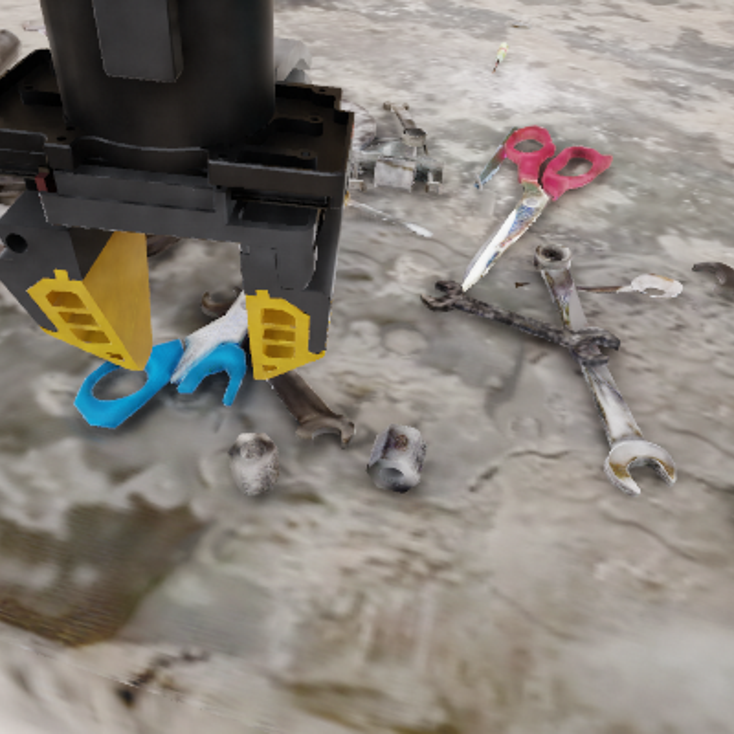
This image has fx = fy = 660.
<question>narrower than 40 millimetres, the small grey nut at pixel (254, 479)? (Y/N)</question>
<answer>Y</answer>
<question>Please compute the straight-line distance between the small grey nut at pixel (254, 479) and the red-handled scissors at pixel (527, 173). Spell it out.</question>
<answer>three hundred eleven millimetres</answer>
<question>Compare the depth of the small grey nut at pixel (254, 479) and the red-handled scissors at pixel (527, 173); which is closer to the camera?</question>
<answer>the small grey nut</answer>
